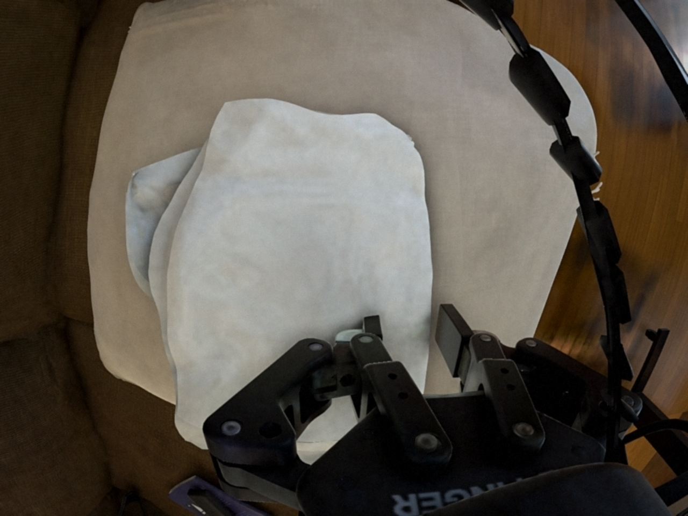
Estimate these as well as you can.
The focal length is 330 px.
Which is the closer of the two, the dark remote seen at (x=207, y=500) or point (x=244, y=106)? Point (x=244, y=106) is closer to the camera.
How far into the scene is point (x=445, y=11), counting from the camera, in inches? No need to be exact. Close to 7 inches.
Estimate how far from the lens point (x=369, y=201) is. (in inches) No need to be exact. Close to 5 inches.
